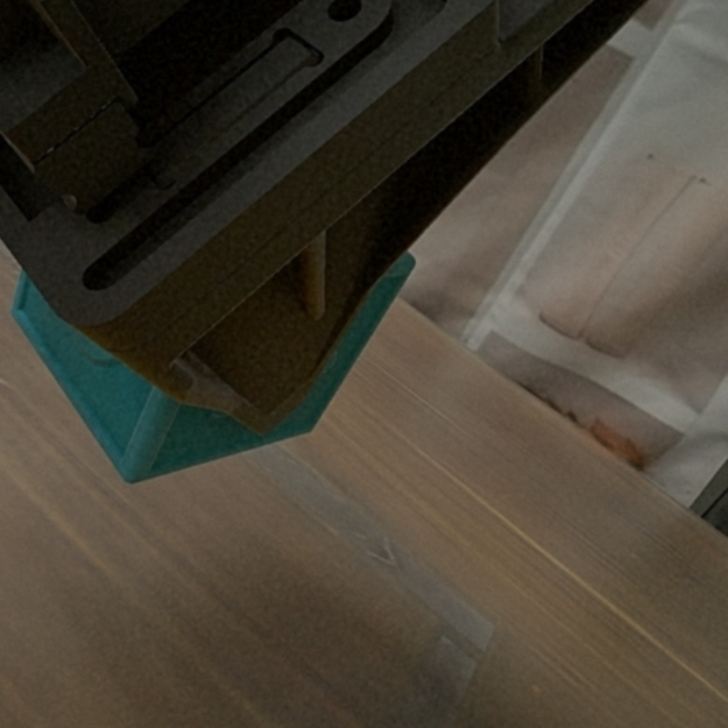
Query: What's the depth of point (575, 648) in this frame? No need to be exact. Reply in plain English.
Result: It's roughly 27 cm from the lens.
Query: Say whether point (423, 101) sits closer to the lens than point (70, 547) does.
Result: Yes.
Query: In terms of distance to the camera, which is greater: point (233, 367) or point (554, 516)? Reply in plain English.
Result: Point (554, 516) is further away.
Query: What depth would a depth sensor at the camera report for point (560, 164)? No need to be exact. Reply in plain English.
Result: I'd estimate 46 cm.
Query: Checking: how far is point (70, 547) from point (423, 101)? No need to be exact. Reply in plain English.
Result: It's about 18 cm.
Query: how far away is point (337, 306) from the camera in this shot
No need to be exact. Reply in plain English.
Result: Maybe 12 cm.
